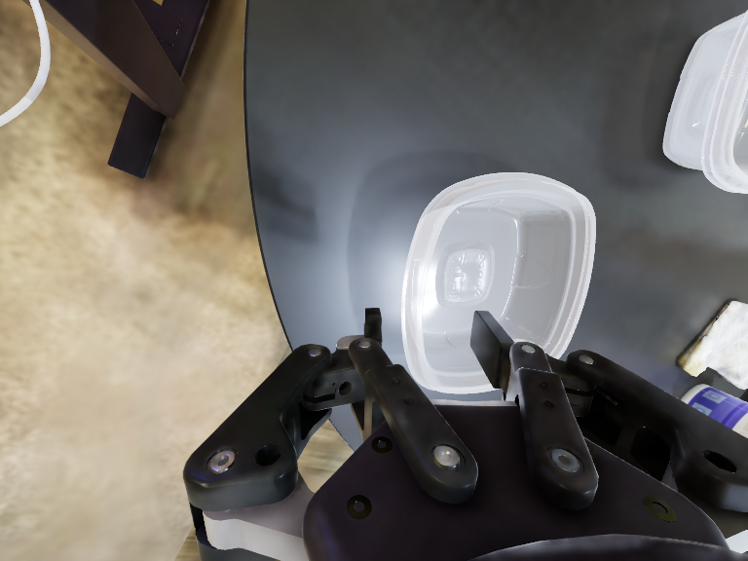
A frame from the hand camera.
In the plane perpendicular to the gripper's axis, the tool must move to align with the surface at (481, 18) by 55 mm right and 189 mm up.
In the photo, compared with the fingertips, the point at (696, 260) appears higher.
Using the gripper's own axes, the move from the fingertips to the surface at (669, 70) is 274 mm right, 177 mm up and 211 mm forward.
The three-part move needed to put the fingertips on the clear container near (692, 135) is 290 mm right, 114 mm up and 183 mm forward.
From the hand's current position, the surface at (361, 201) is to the left.
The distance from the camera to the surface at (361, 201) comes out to 242 mm.
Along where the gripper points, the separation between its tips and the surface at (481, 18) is 132 mm.
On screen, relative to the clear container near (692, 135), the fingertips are lower.
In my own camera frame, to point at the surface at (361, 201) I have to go up.
